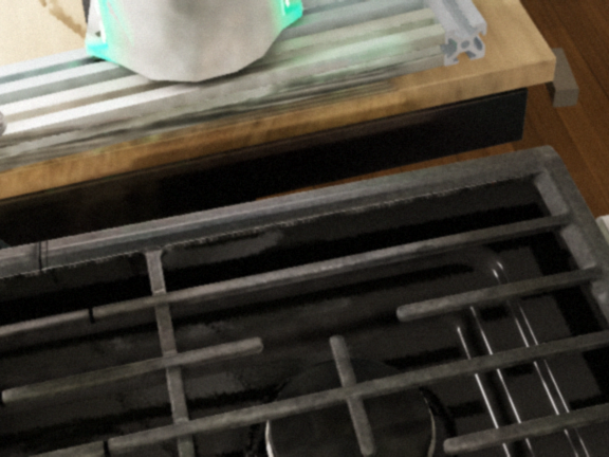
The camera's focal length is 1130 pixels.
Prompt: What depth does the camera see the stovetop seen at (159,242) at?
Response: About 77.1 cm.

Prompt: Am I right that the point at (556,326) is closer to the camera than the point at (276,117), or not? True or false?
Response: True.

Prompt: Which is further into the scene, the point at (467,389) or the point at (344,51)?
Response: The point at (344,51).

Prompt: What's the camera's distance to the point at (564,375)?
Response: About 72.6 cm.

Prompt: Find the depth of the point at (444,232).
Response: About 81.7 cm.

